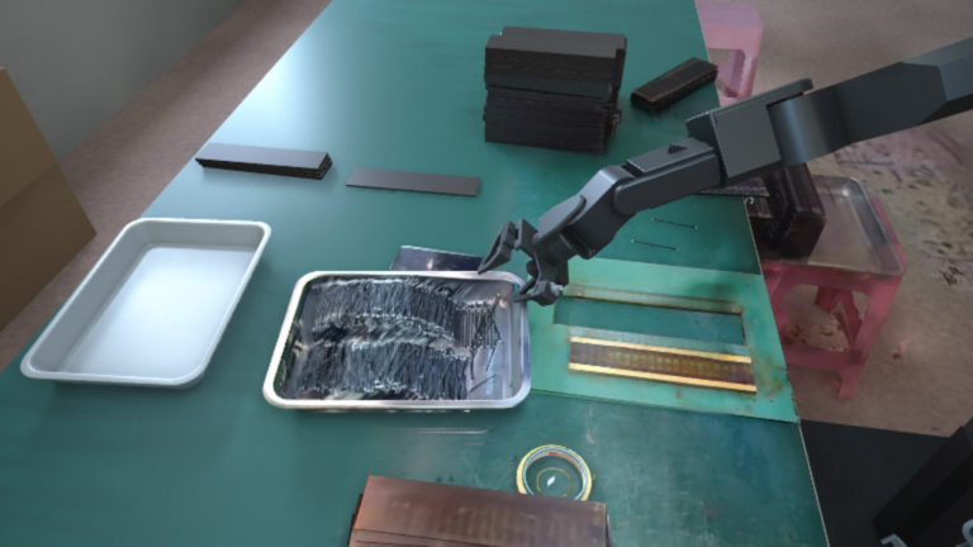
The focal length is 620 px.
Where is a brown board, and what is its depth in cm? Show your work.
Location: (389, 515)
Edges: (361, 502), (605, 531)
Span in the image = sqrt((605 - 361)**2 + (531 - 502)**2) = 246 px
Real span ~ 27.0 cm
Distance from the camera = focal length * real span / span in the image = 620 * 27.0 / 246 = 68.0 cm
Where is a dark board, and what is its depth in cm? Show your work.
Location: (373, 179)
Edges: (349, 176), (477, 187)
Span in the image = sqrt((477 - 349)**2 + (187 - 176)**2) = 128 px
Real span ~ 26.8 cm
Distance from the camera = focal length * real span / span in the image = 620 * 26.8 / 128 = 129.8 cm
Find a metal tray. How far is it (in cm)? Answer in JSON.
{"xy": [478, 290], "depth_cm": 102.5}
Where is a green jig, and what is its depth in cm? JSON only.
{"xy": [607, 360], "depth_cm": 93.3}
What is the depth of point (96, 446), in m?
0.844
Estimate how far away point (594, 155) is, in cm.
135.5
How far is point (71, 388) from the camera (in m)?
0.915
